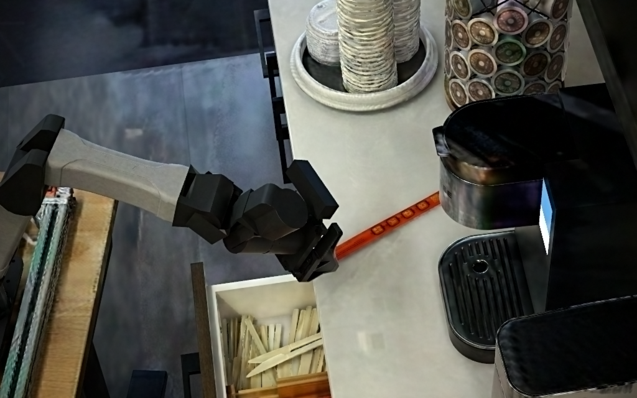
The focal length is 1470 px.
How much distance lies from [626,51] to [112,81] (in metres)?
2.332

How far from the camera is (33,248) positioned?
95.56 inches

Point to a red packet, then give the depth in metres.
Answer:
[339, 251], 2.191 metres

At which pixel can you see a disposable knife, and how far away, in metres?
(241, 356), 2.245 metres

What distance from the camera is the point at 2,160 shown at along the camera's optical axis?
3.532m

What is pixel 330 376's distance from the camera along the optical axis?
2056mm

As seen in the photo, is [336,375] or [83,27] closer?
[336,375]

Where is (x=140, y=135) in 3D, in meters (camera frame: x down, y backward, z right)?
(-0.154, -3.559, -0.431)

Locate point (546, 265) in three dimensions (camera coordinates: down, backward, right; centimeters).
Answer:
(8.6, -191.7, 29.7)

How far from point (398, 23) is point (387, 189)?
28.3 centimetres

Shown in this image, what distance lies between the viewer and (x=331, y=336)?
209.9 cm

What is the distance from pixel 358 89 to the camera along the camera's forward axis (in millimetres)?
2360

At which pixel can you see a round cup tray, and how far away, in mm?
[413, 82], 2375 mm

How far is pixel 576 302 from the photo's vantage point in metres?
1.958

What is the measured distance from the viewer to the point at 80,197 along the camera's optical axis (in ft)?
8.178

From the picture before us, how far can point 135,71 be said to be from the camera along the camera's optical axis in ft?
12.140

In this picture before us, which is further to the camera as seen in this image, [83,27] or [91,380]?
[83,27]

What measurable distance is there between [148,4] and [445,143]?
2.109 m

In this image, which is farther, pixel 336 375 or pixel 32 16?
pixel 32 16

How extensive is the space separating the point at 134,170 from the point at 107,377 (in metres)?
1.262
